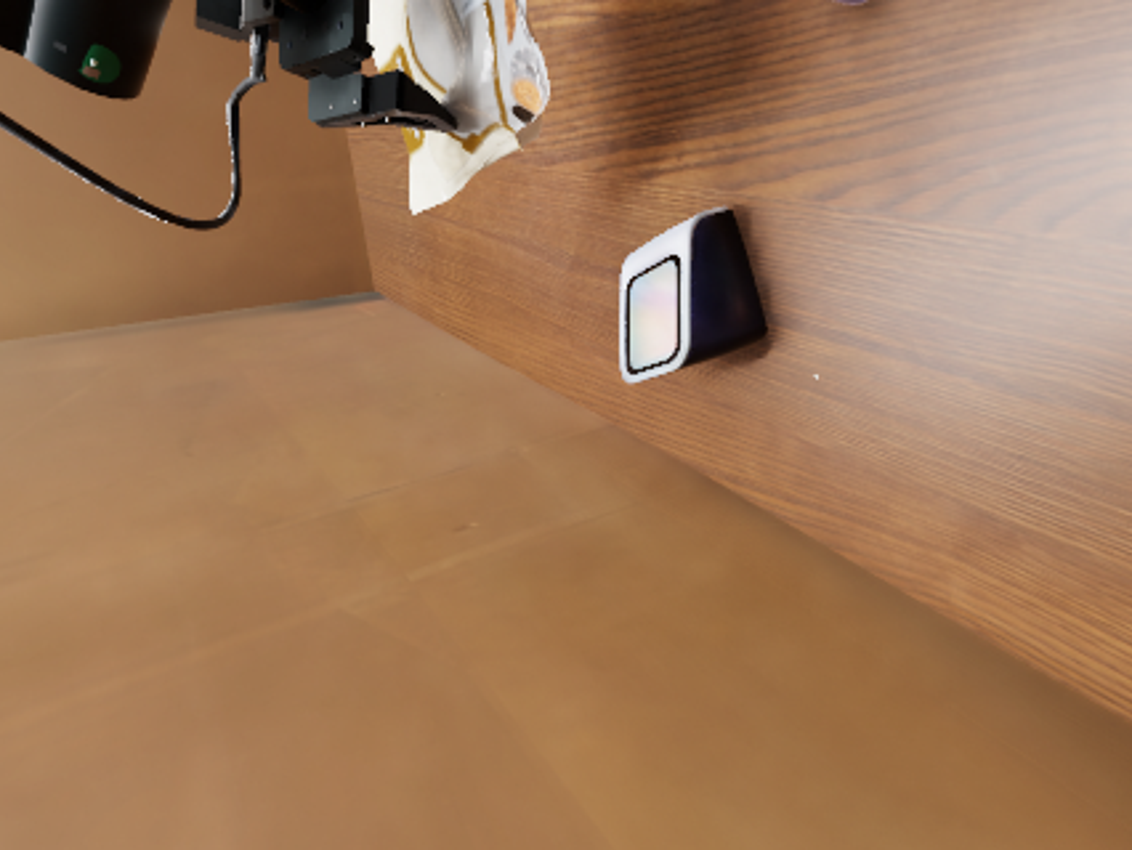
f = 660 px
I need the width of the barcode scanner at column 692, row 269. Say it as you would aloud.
one hundred five millimetres
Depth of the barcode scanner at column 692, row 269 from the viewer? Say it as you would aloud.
four hundred seventy-three millimetres
